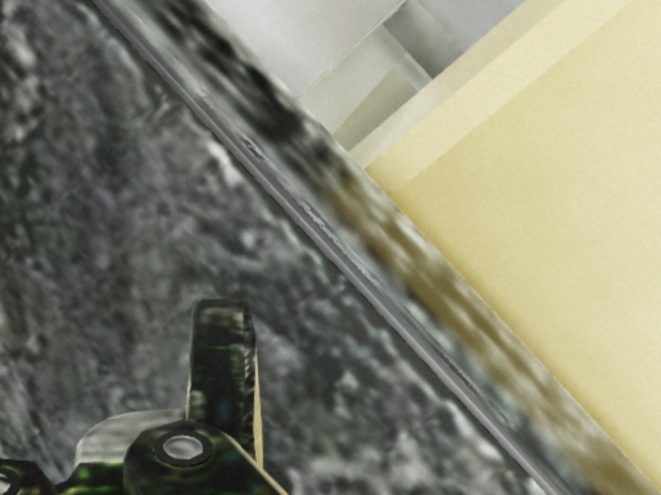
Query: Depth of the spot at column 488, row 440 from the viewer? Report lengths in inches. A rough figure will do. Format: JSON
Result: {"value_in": 14}
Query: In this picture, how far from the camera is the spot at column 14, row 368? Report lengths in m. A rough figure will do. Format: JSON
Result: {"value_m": 0.40}
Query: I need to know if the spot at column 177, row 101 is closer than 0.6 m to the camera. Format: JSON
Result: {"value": true}
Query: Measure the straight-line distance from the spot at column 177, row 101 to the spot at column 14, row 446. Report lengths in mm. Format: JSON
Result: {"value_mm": 147}
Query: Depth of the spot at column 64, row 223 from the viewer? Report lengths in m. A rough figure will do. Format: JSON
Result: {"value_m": 0.38}
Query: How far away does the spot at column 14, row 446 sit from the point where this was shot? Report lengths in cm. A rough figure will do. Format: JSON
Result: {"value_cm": 42}
